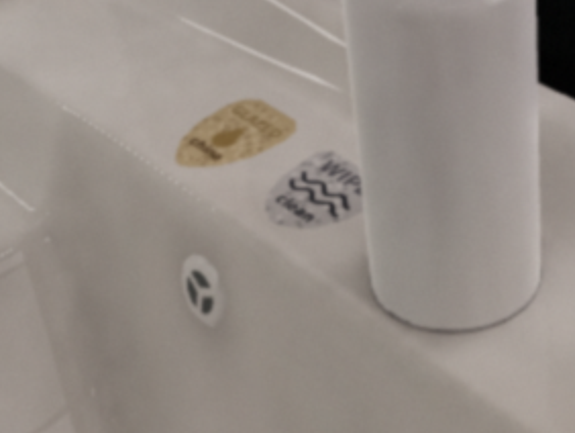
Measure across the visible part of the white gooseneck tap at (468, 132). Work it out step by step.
True size ≈ 5.3 cm
Endpoints: (357, 141), (537, 127)
Size in pixels = √((537 - 357)² + (141 - 127)²) = 181 px
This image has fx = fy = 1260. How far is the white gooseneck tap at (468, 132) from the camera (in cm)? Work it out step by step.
Depth = focal length · true size / size in pixels = 1260 · 5.3 / 181 = 36.9 cm
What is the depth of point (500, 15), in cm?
33.3
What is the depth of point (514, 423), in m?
0.352
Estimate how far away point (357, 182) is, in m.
0.454
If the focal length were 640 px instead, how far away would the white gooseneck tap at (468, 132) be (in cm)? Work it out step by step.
Depth = focal length · true size / size in pixels = 640 · 5.3 / 181 = 18.7 cm
